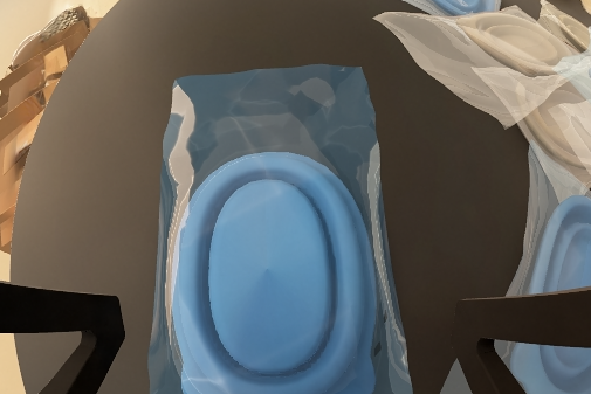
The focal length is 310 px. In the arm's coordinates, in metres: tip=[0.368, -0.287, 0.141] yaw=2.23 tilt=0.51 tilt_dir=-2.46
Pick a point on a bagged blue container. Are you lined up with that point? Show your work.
Bagged blue container: at (240, 267)
Where the gripper would land: (290, 333)
Gap right in the picture ≈ -0.023 m
Gap up in the picture ≈ 0.028 m
Picture right, in the arm's axes = (cos(yaw), sin(yaw)) = (cos(2.23), sin(2.23)) = (-0.612, 0.790)
Picture up, in the arm's axes = (-sin(yaw), cos(yaw)) = (-0.790, -0.612)
Move = gap right × picture right + gap up × picture up = -0.023 × (-0.612, 0.790) + 0.028 × (-0.790, -0.612) = (-0.008, -0.035) m
Target = tip + move = (0.368, -0.287) + (-0.008, -0.035) = (0.360, -0.322) m
Distance to move = √((-0.008)² + (-0.035)²) = 0.036 m
Lined up (within 0.02 m)? 0.036 ≥ 0.02, so no
